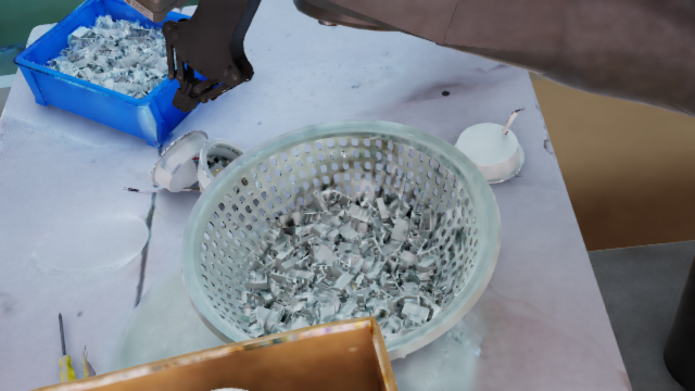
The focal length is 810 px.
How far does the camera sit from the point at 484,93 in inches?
34.63

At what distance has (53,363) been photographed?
2.309 feet

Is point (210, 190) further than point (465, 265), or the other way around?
point (210, 190)

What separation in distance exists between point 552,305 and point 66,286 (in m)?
0.445

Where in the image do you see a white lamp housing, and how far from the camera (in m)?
(167, 171), 0.782 m

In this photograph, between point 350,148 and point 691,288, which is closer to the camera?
point 350,148

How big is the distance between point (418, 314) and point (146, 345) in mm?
242

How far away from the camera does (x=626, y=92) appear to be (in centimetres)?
29.9

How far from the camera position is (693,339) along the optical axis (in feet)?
3.684

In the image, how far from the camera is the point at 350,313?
0.662 m

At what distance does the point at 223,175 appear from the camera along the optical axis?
2.333 ft

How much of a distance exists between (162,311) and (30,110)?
0.362 meters

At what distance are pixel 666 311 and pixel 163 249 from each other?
86.8 centimetres

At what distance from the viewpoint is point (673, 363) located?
1.197 meters

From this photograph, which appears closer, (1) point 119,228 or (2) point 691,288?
(1) point 119,228

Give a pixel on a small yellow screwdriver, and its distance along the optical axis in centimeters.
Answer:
(66,373), 68.3 centimeters

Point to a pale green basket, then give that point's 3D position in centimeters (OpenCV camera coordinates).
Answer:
[427, 143], at (7.0, -4.5, 70.4)

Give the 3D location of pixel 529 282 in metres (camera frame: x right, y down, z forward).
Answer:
(0.159, 0.076, 0.706)

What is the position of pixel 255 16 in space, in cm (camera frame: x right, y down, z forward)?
(-11.6, -22.7, 102.6)

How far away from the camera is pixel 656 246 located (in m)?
1.383
